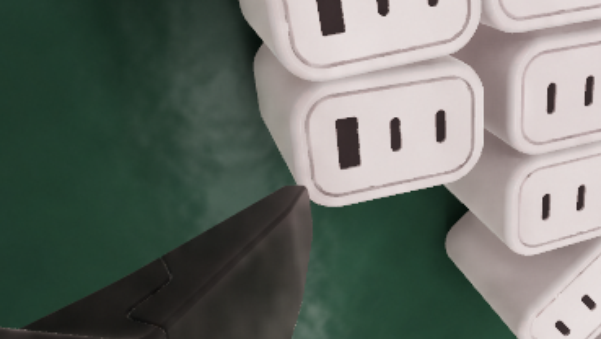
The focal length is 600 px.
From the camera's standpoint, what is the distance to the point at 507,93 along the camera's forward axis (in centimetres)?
13.1

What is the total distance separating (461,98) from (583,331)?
0.09m

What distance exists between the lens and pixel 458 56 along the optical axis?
0.501 feet

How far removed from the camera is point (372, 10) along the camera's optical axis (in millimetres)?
117

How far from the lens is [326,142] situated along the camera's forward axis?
125mm

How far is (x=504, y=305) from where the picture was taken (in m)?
0.17

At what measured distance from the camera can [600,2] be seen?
0.413 feet

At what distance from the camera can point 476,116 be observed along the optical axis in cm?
13.0

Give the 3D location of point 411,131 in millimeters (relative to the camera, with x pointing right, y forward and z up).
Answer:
(24, 128, 8)

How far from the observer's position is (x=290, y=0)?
113 millimetres

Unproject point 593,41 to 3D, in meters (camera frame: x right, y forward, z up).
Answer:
(0.068, 0.129, 0.030)

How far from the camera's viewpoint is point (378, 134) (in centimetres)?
12.7

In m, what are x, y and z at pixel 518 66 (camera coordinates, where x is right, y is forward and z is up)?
(0.049, 0.128, 0.023)
